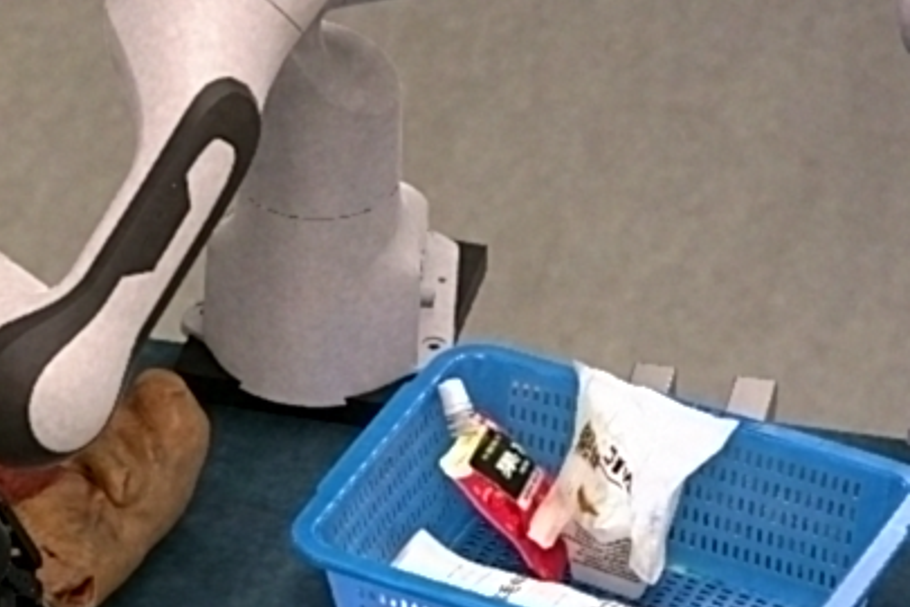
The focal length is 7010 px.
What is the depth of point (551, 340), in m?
6.086
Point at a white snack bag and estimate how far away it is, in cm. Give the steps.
Pixel: (614, 477)
Endpoints: (584, 582), (655, 392)
Span in the image = sqrt((655 - 584)**2 + (582 - 392)**2) = 203 px
Real span ~ 13.5 cm
Depth = focal length * real span / span in the image = 7010 * 13.5 / 203 = 466.2 cm
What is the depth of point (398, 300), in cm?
468.2
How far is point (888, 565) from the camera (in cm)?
440.2
